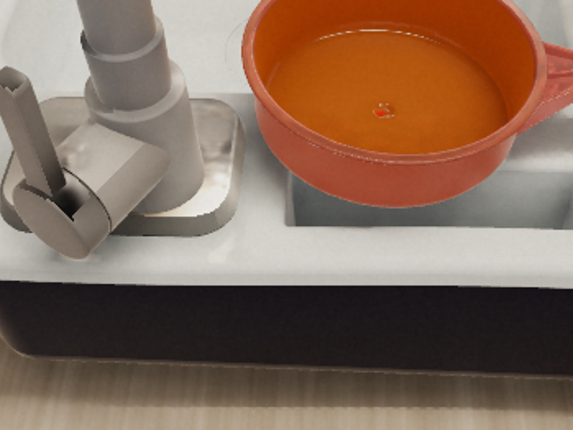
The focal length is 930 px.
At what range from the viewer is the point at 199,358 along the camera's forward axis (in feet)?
1.083

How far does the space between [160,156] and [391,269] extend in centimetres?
7.5

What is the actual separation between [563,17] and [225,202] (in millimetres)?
150

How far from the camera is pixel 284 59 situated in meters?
0.317

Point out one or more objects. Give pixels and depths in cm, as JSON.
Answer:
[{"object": "orange kitchen utensil", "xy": [373, 54], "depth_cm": 32.1}]

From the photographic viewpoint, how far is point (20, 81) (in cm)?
21.2

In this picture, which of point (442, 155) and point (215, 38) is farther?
point (215, 38)

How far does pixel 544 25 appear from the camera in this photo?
361 mm

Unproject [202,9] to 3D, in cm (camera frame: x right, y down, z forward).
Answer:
(-4.0, -9.7, 43.9)

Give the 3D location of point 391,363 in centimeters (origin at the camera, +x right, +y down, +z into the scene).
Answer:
(3.6, 5.2, 32.4)

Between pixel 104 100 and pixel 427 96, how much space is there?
0.370ft

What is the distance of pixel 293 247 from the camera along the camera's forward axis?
0.906 ft

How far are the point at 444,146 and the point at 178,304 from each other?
3.89 inches

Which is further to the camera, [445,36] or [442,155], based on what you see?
[445,36]

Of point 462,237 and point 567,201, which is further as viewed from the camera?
point 567,201

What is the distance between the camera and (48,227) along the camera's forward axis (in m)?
0.250

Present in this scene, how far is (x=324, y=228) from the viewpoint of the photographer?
11.03 inches

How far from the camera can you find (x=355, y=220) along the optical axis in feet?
1.040
